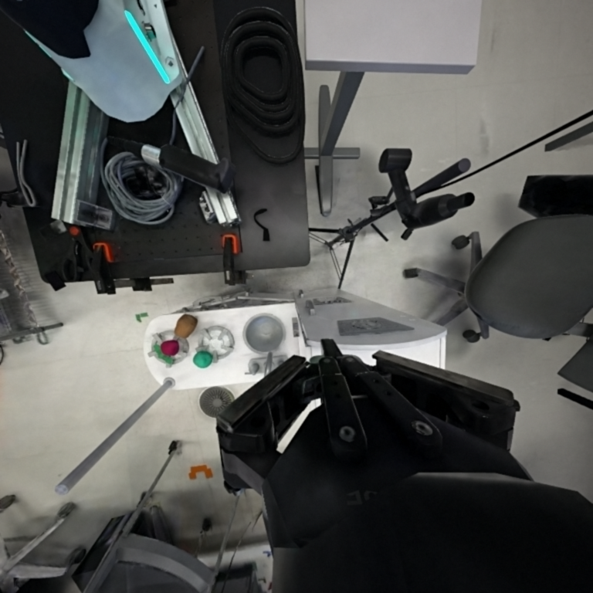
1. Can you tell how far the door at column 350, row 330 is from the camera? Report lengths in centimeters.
34.8
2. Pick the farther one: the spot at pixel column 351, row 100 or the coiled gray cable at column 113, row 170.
spot at pixel column 351, row 100
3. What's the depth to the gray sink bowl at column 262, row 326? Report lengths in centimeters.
77.2
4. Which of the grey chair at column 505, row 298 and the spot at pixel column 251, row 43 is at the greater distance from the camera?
grey chair at column 505, row 298
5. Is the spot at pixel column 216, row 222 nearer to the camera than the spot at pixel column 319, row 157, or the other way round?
spot at pixel column 216, row 222
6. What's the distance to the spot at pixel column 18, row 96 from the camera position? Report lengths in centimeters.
36.1
